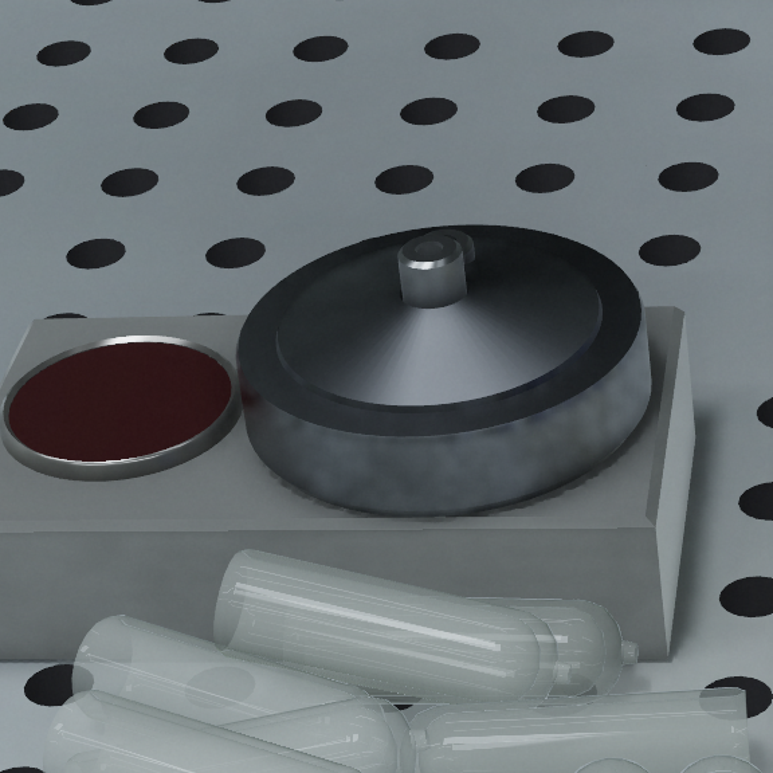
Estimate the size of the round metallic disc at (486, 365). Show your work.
Actual span ≈ 5.8 cm
Endpoints: (240, 393), (647, 348)
Span in the image = √((647 − 240)² + (393 − 348)²) = 409 px
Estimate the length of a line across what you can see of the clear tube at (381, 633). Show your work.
Actual span ≈ 4.9 cm
Endpoints: (217, 598), (571, 674)
Span in the image = √((571 − 217)² + (674 − 598)²) = 362 px
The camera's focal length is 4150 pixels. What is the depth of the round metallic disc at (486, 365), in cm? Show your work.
Depth = focal length × actual span ÷ span in the image = 4150 × 5.8 ÷ 409 = 58.9 cm
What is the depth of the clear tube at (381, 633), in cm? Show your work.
Depth = focal length × actual span ÷ span in the image = 4150 × 4.9 ÷ 362 = 56.2 cm
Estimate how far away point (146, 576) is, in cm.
59.2
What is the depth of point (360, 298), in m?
0.596
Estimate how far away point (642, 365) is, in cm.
58.8
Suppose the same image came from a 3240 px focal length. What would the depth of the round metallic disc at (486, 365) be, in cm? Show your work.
Depth = focal length × actual span ÷ span in the image = 3240 × 5.8 ÷ 409 = 45.9 cm
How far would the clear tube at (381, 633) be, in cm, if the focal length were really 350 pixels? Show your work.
Depth = focal length × actual span ÷ span in the image = 350 × 4.9 ÷ 362 = 4.7 cm
